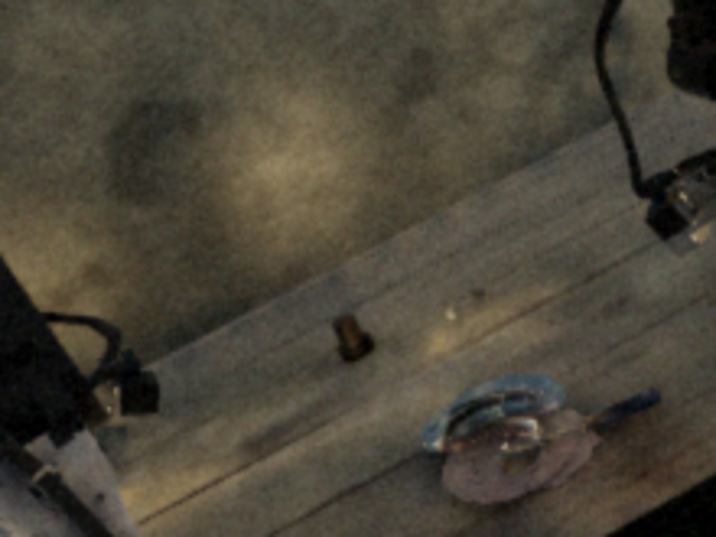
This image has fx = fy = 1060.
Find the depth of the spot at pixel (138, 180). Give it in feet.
6.4 ft
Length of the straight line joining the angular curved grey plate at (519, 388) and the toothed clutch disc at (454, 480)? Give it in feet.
0.3 ft
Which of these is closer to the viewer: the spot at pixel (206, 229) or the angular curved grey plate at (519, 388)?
the angular curved grey plate at (519, 388)
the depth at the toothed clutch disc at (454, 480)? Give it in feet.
2.7 ft
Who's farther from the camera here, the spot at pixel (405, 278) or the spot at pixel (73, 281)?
the spot at pixel (73, 281)
